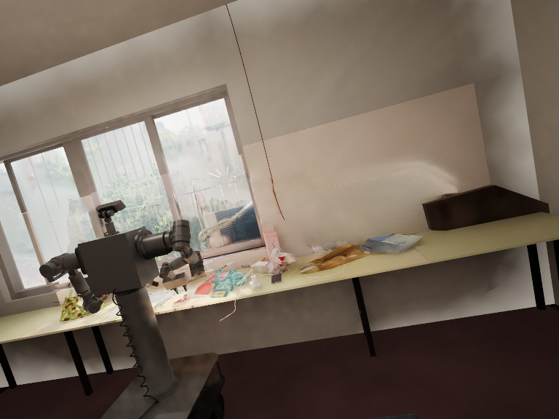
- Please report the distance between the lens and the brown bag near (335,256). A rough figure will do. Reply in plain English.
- 207 centimetres.
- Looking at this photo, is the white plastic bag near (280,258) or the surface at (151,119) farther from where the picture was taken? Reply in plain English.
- The surface at (151,119), it's more distant.
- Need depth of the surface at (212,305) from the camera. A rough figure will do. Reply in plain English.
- I'd estimate 257 centimetres.
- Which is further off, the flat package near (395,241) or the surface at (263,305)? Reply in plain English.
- Farther: the surface at (263,305)
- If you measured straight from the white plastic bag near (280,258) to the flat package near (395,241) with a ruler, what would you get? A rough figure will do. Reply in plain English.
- 82 centimetres
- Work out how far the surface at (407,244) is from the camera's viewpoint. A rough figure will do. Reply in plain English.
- Roughly 193 centimetres from the viewpoint.
